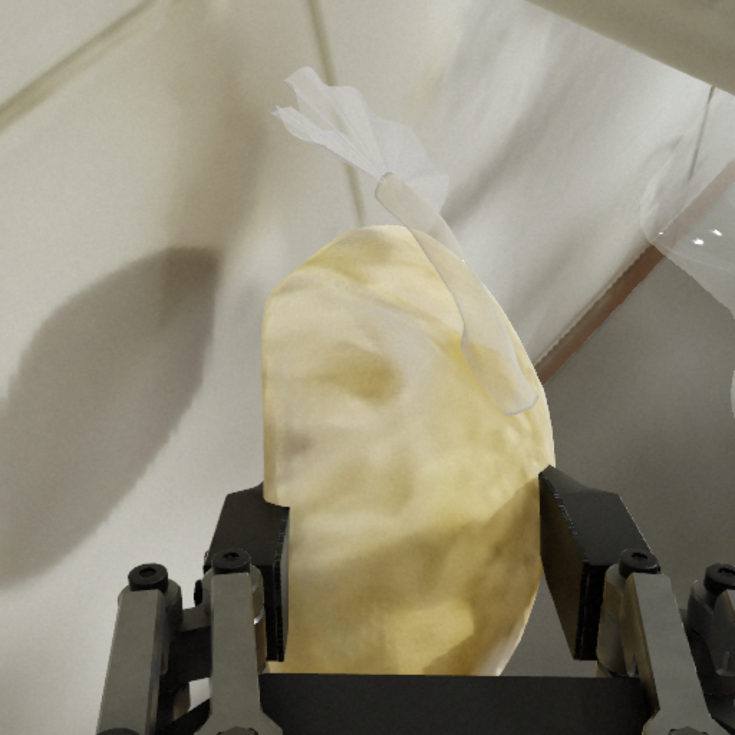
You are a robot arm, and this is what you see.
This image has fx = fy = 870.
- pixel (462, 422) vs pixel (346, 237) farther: Pixel (346, 237)
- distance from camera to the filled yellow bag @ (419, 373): 7.0 in
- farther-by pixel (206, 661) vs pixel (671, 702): 1.5 in
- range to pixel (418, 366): 7.0 in
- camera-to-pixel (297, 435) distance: 6.8 in
